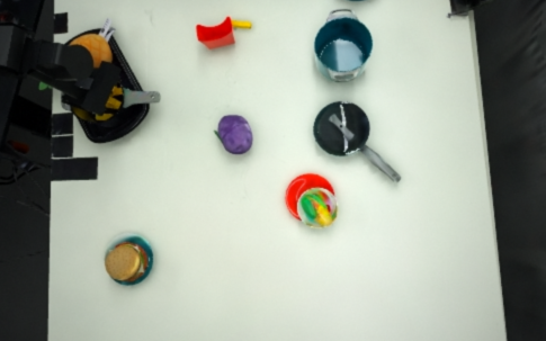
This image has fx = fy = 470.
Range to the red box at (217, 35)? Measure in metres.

1.027 meters

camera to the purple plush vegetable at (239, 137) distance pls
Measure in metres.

0.946 meters

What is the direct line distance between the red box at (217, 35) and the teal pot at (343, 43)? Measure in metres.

0.272 meters

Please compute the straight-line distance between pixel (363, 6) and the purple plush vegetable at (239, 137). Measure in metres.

0.396 meters

